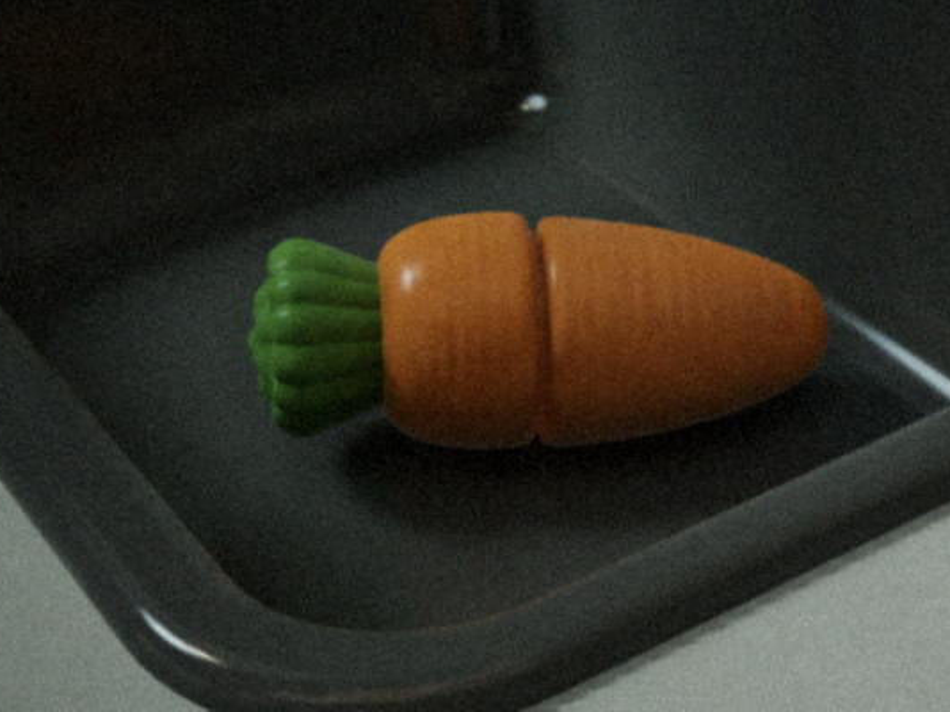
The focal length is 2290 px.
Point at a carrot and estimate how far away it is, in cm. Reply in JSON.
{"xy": [643, 360], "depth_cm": 34.8}
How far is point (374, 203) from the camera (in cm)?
43.7
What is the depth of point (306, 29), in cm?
44.8
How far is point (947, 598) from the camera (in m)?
0.242
